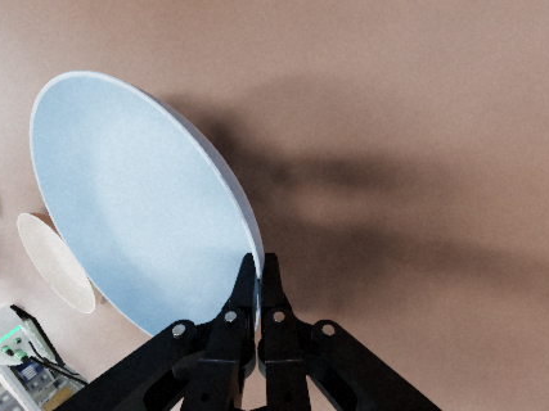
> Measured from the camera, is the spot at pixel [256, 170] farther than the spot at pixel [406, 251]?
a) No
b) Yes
b) Yes
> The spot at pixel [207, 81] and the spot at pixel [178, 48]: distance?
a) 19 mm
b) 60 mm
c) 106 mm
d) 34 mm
d) 34 mm
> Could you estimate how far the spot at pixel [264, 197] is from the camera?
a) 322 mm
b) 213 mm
b) 213 mm
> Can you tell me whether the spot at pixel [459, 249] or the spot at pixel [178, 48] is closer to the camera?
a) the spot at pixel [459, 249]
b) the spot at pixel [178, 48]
a) the spot at pixel [459, 249]
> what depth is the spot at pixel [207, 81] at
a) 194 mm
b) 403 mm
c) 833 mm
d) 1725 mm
a) 194 mm
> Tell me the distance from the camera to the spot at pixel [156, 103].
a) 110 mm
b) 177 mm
a) 110 mm
